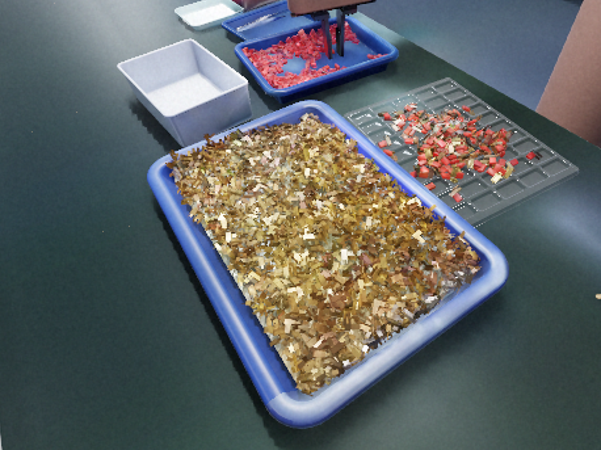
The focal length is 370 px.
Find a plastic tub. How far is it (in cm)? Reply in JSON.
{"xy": [192, 99], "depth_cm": 61.4}
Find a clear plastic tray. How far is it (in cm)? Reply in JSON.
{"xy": [446, 91], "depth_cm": 60.3}
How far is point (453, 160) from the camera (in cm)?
48.9
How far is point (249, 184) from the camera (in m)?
0.443
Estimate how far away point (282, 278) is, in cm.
37.2
